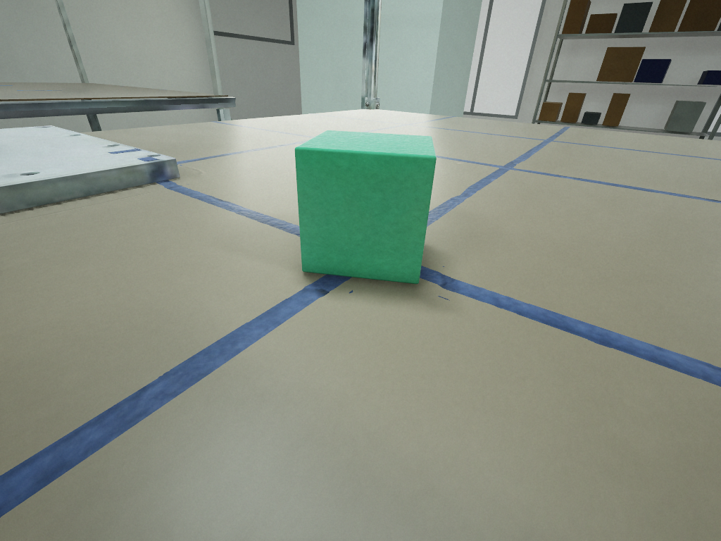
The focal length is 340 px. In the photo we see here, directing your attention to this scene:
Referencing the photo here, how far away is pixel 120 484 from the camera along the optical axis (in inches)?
2.67

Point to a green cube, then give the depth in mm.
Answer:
[343, 189], 121 mm

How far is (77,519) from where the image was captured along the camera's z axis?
62 mm

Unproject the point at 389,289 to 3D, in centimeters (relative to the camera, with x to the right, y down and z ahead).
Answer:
(1.1, 0.8, 13.3)

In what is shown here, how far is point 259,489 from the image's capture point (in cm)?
6.8

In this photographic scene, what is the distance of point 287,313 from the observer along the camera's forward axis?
0.118 meters

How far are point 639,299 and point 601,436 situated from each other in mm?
80

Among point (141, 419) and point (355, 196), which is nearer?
point (141, 419)

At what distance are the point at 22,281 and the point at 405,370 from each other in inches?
5.90

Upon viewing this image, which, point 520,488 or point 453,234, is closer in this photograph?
point 520,488

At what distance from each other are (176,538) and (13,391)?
64 mm

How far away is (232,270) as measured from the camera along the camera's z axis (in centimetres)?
14.2

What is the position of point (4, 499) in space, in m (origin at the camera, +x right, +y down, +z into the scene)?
(-0.069, 0.044, 0.065)

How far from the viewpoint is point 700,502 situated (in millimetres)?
68

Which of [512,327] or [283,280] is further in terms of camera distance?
[283,280]

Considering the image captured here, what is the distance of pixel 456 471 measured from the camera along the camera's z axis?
0.072 metres

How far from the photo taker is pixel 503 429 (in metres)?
0.081

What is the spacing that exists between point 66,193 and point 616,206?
363 millimetres
